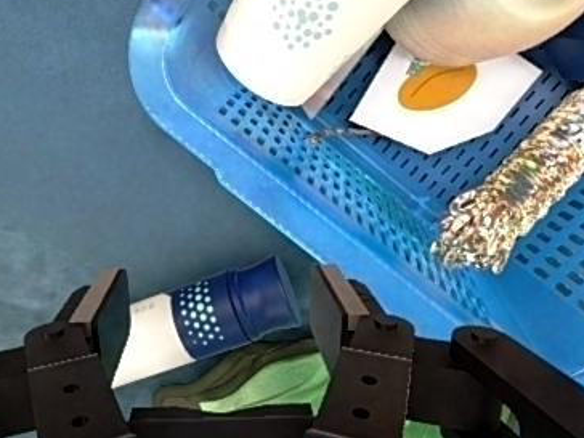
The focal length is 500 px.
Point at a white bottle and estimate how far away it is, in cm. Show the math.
Location: (164, 323)
Edge pixels: (159, 295), (182, 364)
Span in pixels = sqrt((182 - 159)^2 + (364 - 295)^2) = 73 px
Actual span: about 4.6 cm
Depth = focal length * actual span / span in pixels = 500 * 4.6 / 73 = 31.5 cm
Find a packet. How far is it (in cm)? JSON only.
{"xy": [443, 113], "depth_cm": 28.5}
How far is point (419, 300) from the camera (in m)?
0.223
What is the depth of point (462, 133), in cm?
29.4
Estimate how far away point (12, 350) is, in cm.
11.1
